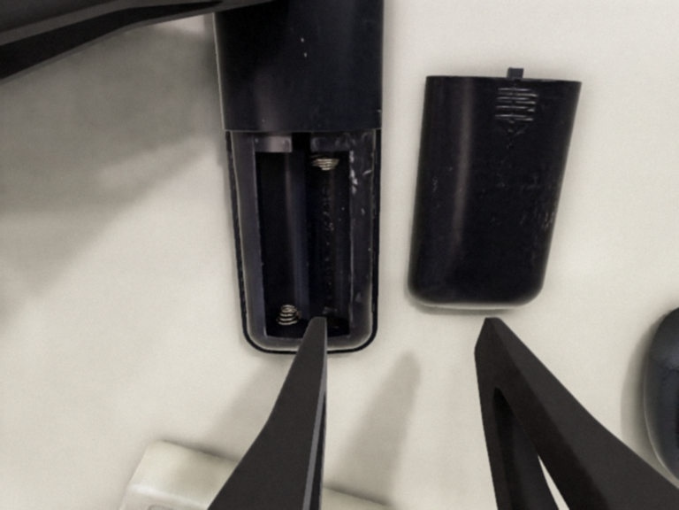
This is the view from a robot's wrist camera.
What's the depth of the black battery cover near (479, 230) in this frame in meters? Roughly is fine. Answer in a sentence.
In camera coordinates, the black battery cover near (479, 230) has a depth of 0.11 m.
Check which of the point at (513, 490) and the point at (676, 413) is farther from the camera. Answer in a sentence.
Of the point at (513, 490) and the point at (676, 413), the one farther from the camera is the point at (676, 413).
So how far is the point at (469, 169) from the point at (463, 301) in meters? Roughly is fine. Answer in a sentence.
The distance from the point at (469, 169) to the point at (463, 301) is 0.03 m.
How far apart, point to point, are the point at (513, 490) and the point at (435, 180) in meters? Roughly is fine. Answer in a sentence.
The 3D distance between the point at (513, 490) and the point at (435, 180) comes to 0.07 m.
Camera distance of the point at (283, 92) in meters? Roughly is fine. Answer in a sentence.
The range from the camera to the point at (283, 92) is 0.10 m.
